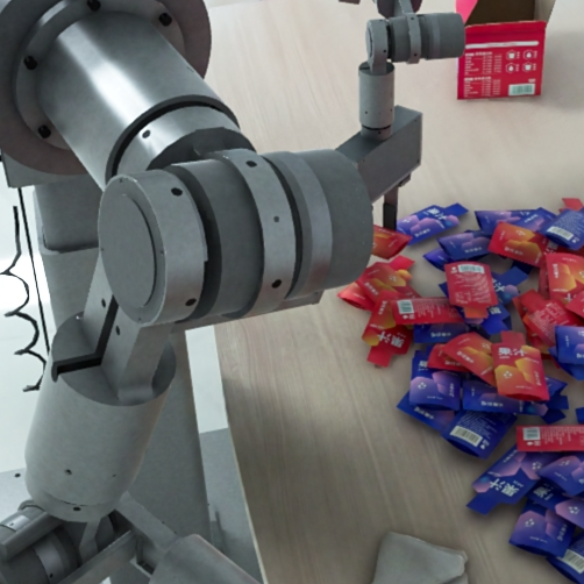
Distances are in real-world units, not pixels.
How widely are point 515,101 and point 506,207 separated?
0.341 metres

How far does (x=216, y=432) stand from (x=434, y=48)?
0.805 meters

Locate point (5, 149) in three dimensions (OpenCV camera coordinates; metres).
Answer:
(-0.246, -0.123, 1.062)

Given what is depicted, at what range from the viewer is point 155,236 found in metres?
0.827

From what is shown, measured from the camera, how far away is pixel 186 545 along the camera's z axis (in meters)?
1.110

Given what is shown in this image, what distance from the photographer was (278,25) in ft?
8.201

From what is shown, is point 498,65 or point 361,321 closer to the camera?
point 361,321

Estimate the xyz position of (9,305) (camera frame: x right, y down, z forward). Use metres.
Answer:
(-0.688, 0.032, 3.019)

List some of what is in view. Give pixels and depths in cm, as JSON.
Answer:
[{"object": "red pouch", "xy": [524, 377], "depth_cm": 155.1}, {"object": "red box", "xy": [485, 0], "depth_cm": 234.1}]

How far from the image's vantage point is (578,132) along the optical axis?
6.949 ft

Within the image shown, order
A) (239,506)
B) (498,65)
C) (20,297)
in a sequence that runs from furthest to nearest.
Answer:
(20,297), (498,65), (239,506)

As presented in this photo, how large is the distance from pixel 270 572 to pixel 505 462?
0.320 m

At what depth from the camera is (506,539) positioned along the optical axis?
55.95 inches

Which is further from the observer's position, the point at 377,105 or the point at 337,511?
the point at 377,105

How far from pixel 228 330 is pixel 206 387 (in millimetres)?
1024

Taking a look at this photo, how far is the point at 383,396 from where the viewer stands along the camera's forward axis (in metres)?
1.620

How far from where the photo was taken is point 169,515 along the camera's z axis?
1.676 meters

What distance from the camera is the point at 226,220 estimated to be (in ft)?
2.764
